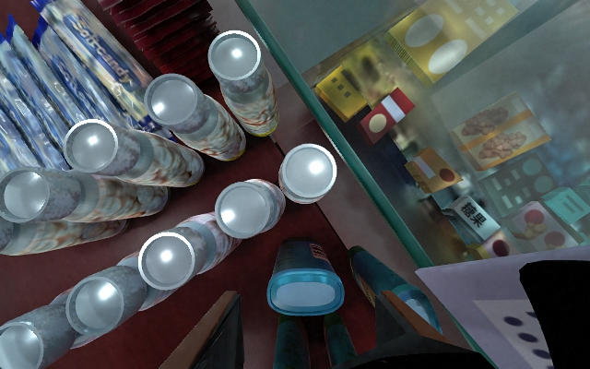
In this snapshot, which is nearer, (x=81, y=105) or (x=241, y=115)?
(x=241, y=115)

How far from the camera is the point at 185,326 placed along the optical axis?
6.28 inches

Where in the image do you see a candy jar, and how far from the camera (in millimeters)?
[159,170], 112 millimeters

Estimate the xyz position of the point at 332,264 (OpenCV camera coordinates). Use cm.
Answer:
(3.6, 7.7, 16.4)

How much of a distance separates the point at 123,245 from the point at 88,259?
1.33 inches

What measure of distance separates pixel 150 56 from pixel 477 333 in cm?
23.5

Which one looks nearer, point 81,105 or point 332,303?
point 332,303

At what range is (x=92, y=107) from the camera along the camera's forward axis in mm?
153

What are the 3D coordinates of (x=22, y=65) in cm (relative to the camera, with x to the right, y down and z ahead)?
(-24.2, -10.5, 15.2)

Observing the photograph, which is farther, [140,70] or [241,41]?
[140,70]

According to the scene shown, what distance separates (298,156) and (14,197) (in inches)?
5.65

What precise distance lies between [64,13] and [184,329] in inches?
12.49

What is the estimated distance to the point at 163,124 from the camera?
88 mm

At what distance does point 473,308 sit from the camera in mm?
67

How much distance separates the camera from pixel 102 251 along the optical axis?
0.534ft

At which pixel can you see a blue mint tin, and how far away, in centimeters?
[313,279], 8.9 centimeters

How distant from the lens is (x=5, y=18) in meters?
0.176

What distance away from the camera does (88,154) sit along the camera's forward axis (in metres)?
0.087

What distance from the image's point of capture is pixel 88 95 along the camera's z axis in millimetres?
153
